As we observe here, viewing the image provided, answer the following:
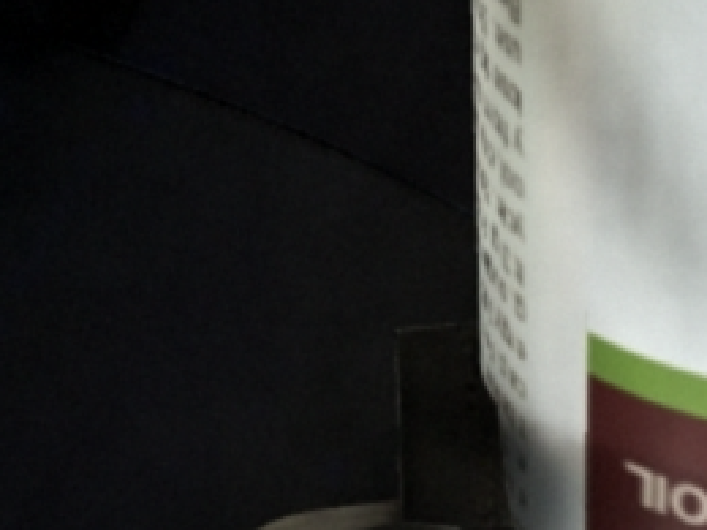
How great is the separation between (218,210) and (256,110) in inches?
0.72

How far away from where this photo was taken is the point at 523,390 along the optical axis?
0.474 feet

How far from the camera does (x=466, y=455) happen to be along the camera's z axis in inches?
5.68

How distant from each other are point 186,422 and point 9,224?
0.04 m

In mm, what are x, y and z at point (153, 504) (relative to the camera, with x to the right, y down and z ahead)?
(-27, 32, 278)

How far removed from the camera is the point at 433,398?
153 mm

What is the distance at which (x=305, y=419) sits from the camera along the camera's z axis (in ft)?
0.94

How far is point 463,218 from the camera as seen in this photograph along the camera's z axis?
1.010ft

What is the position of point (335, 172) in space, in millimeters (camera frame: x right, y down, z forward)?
(-3, -14, 305)

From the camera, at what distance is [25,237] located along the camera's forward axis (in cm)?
29.5

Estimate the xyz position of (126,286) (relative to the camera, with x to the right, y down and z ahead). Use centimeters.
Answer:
(-3.2, 0.3, 29.2)

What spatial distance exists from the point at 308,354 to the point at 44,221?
4.2cm

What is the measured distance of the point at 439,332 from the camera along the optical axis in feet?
0.54

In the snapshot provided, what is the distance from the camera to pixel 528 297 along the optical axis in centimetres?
13.9

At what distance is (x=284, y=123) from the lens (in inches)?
12.10
